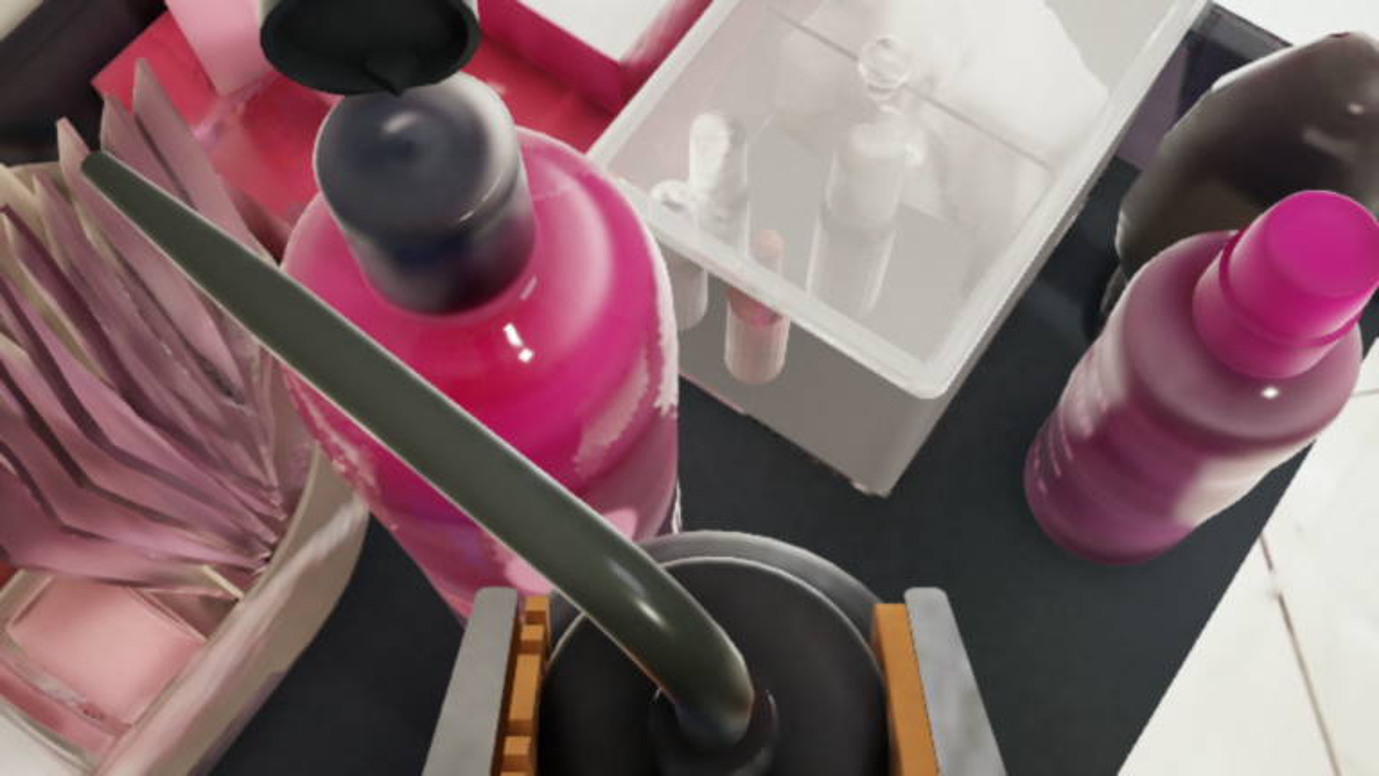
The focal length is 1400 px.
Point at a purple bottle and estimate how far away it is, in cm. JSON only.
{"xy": [1162, 428], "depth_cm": 30.8}
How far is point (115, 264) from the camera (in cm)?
34.4
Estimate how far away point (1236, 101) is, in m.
0.33
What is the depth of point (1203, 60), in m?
0.40
